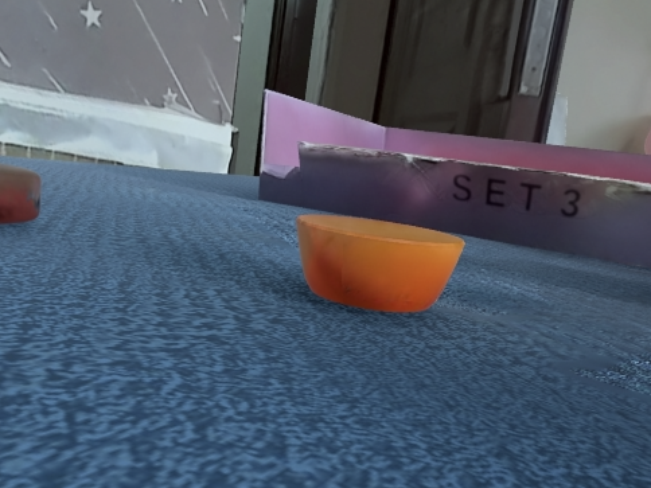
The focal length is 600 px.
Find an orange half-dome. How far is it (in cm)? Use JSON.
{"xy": [367, 261], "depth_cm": 12.5}
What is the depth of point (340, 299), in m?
0.131
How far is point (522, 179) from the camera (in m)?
0.312
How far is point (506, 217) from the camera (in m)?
0.325
